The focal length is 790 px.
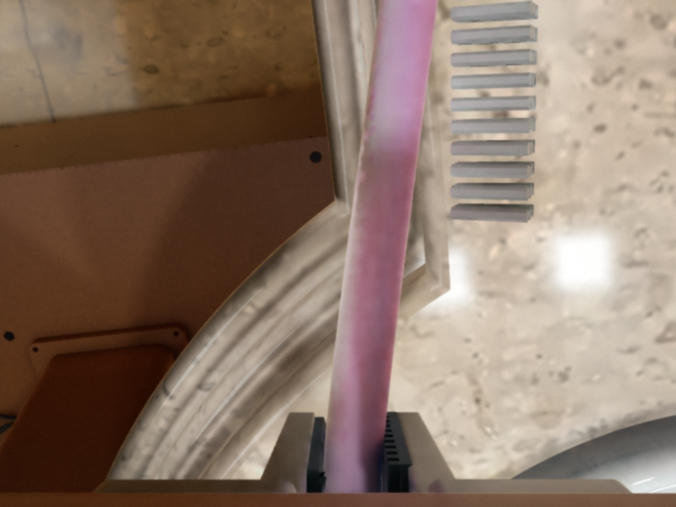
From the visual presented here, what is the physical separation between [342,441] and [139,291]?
752mm

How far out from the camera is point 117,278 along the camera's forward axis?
0.864 m

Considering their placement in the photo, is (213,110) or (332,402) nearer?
(332,402)

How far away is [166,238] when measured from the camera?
0.846 meters

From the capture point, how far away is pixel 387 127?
150mm

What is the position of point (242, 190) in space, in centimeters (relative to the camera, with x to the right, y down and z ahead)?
(-9.9, -6.5, 82.4)

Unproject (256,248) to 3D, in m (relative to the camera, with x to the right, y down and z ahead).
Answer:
(-0.088, -0.006, 0.852)

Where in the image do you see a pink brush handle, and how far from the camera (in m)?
(384, 202), 0.150 m

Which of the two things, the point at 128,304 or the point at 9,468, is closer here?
the point at 9,468

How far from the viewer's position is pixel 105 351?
88.2cm

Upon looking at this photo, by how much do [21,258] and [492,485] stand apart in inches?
32.77

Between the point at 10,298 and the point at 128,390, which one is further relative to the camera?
the point at 10,298

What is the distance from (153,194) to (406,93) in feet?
2.314

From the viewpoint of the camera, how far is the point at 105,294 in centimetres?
87.2

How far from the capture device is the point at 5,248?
0.847m

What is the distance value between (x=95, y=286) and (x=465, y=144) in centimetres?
76.4

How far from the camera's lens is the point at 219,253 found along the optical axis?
0.854m

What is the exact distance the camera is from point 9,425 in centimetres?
86.8
